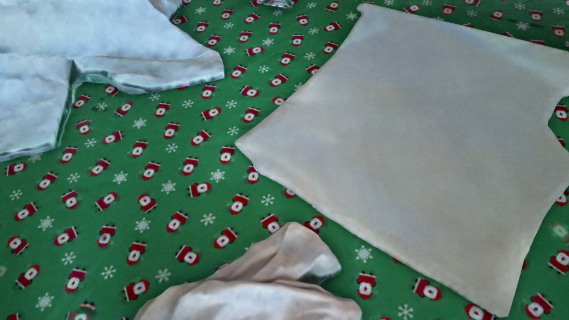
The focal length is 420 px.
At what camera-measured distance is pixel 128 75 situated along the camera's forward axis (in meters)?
0.465

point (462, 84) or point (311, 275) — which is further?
point (462, 84)

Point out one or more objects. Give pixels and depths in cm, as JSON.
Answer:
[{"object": "flat white garment", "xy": [434, 148], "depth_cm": 40.0}]

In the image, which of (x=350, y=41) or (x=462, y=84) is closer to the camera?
(x=462, y=84)

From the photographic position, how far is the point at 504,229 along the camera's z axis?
35.0cm

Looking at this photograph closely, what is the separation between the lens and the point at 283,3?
0.530 m

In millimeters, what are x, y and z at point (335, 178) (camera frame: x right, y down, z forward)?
(48, 17, 390)

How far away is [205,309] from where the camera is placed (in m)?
0.314

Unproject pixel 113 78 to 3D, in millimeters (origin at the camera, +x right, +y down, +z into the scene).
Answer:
(-191, -91, 466)

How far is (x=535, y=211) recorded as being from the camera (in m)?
0.356

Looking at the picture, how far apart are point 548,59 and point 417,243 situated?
0.271m

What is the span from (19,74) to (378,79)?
39.1cm

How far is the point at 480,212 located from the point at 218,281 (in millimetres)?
229

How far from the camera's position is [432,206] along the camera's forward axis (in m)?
0.366

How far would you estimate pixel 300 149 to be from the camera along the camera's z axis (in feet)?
1.352

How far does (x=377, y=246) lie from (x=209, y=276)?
0.143m

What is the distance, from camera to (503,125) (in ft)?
1.339

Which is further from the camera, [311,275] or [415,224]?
[415,224]
